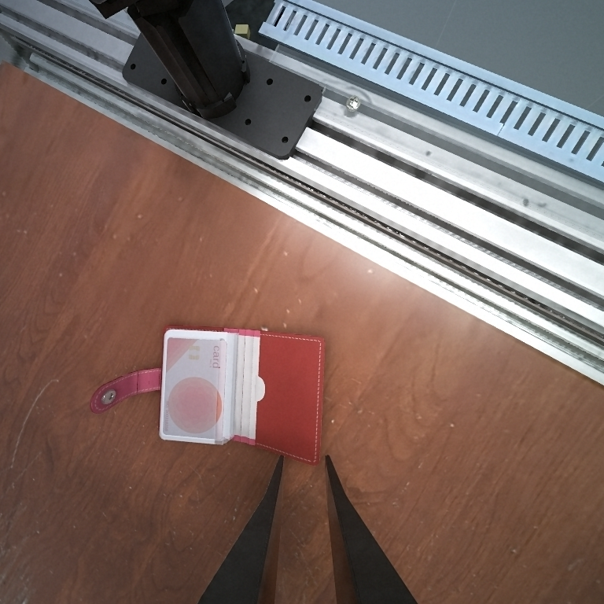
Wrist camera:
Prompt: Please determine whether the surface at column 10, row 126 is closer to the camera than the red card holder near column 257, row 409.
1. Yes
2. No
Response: 2

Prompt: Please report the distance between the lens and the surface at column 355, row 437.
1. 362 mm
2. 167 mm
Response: 2

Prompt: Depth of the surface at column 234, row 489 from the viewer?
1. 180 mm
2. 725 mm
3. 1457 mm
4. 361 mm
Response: 1

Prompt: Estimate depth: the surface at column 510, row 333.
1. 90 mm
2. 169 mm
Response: 2

